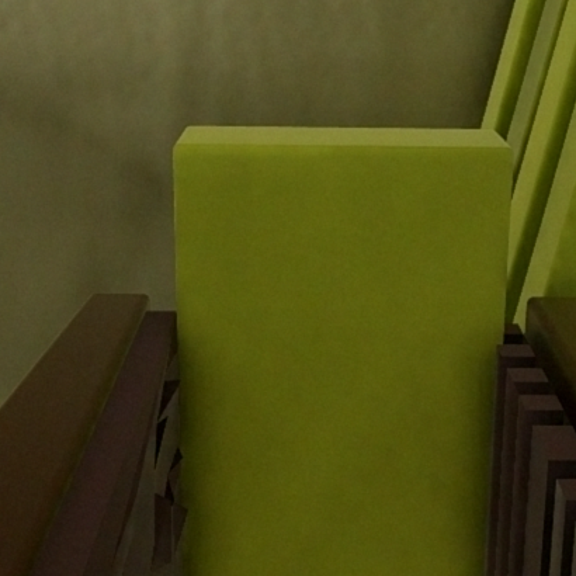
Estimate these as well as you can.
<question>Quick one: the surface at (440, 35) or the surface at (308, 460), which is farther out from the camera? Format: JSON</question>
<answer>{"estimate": "surface at (440, 35)"}</answer>
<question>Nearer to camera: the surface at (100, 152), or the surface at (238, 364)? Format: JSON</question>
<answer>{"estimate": "surface at (238, 364)"}</answer>
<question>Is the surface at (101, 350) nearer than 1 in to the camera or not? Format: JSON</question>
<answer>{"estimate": false}</answer>
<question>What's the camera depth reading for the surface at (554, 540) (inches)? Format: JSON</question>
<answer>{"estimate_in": 2.1}</answer>
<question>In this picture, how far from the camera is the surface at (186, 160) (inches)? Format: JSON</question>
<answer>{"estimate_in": 2.7}</answer>
